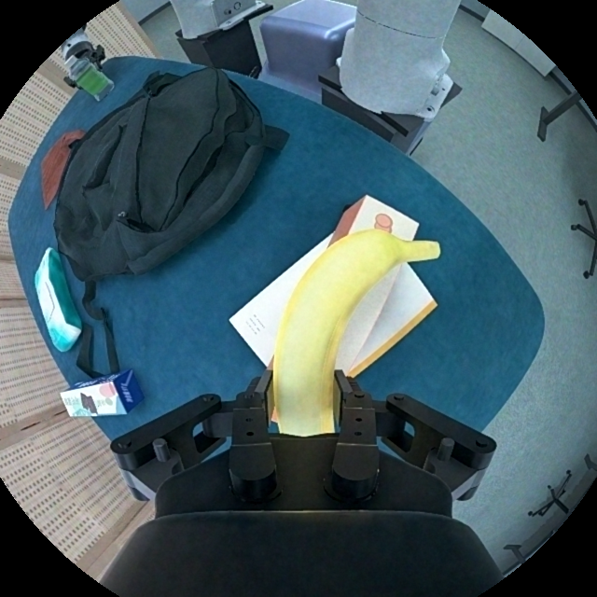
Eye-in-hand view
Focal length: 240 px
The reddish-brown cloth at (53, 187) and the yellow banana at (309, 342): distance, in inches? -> about 27.9 inches
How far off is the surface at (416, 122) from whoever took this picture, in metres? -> about 0.248 metres
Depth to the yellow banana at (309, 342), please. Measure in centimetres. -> about 11.8 centimetres
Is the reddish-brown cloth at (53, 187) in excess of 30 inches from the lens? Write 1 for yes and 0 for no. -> 0
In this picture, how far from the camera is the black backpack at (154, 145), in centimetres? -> about 24.4 centimetres
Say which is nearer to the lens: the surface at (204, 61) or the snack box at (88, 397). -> the snack box at (88, 397)
